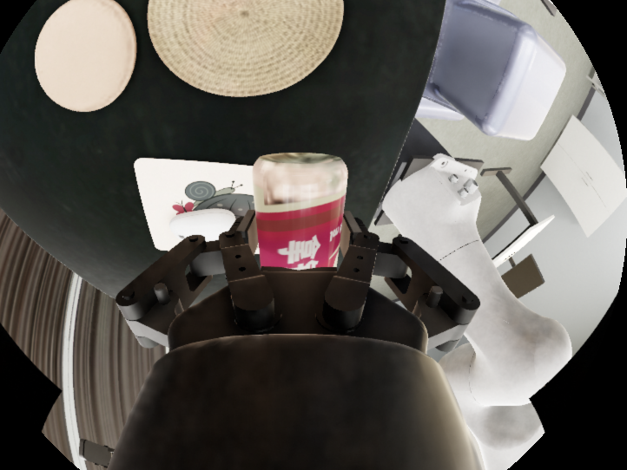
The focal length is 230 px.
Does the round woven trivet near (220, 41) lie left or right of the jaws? Should be left.
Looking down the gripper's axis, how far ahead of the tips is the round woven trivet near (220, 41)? The round woven trivet near (220, 41) is 3.6cm ahead.
